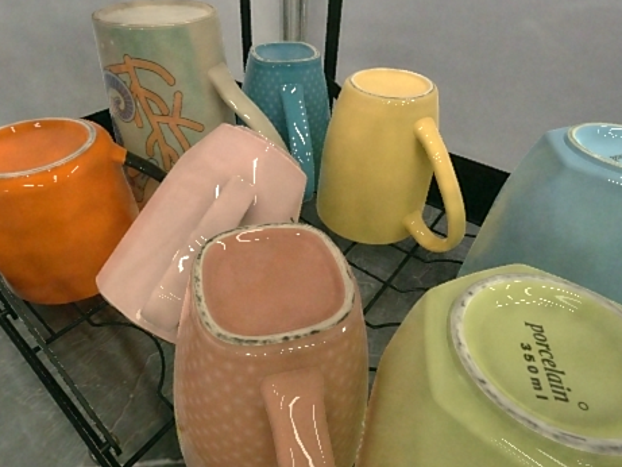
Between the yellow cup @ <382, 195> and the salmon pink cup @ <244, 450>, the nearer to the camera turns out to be the salmon pink cup.
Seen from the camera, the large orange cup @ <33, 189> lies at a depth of 18.0 centimeters.
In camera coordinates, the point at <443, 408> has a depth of 9.1 centimeters.
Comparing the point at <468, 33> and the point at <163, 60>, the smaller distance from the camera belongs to the point at <163, 60>.
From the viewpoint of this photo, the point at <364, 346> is 12.7 centimeters away.
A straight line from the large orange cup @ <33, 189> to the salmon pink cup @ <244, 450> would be 15.7 centimeters long.
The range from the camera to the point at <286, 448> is 10.2 centimeters.
